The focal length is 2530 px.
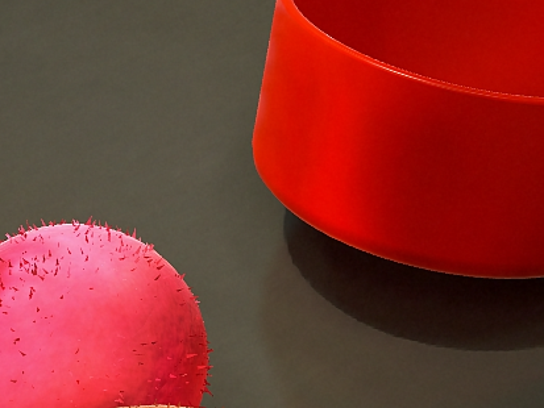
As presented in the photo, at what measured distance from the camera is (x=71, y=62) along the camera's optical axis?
515 millimetres

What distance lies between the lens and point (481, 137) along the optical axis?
0.415 meters

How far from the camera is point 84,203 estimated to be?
475 mm

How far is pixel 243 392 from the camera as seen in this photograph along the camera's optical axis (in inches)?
16.90

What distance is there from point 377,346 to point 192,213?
0.171 feet

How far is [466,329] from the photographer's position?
17.38 inches

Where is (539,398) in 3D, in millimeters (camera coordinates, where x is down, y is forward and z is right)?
(33, 426, 45)

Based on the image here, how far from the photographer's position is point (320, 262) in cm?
45.8

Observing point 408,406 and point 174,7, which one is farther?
point 174,7

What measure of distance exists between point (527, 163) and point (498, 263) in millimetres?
19

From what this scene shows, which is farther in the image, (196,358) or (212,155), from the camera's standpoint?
(212,155)

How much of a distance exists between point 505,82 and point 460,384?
0.251 ft

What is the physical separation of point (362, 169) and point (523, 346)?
0.044 meters

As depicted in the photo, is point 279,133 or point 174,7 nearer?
point 279,133

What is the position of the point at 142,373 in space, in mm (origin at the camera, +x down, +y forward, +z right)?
(23, 340, -17)

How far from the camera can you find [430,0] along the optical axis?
0.477 m

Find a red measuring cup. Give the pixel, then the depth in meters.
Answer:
(373, 152), 0.421 meters

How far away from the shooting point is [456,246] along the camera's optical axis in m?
0.423
